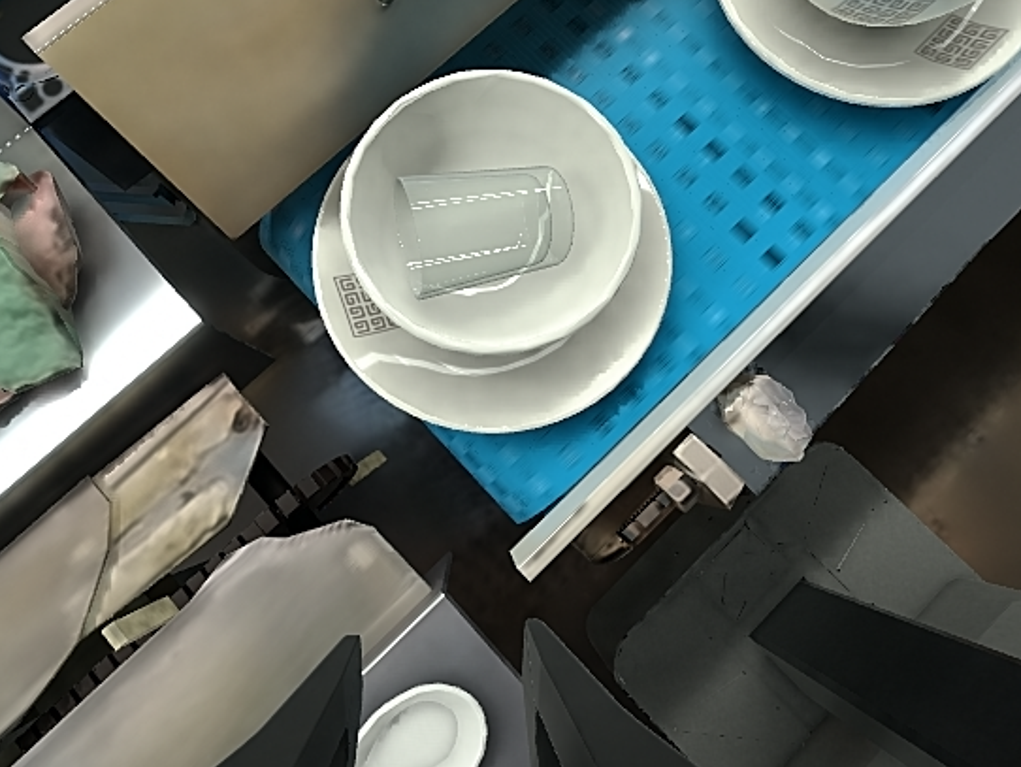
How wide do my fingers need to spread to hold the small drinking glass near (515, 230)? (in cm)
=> 4.1 centimeters
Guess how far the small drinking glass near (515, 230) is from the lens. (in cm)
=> 20.5 centimeters
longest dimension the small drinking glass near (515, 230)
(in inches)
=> 2.9 inches
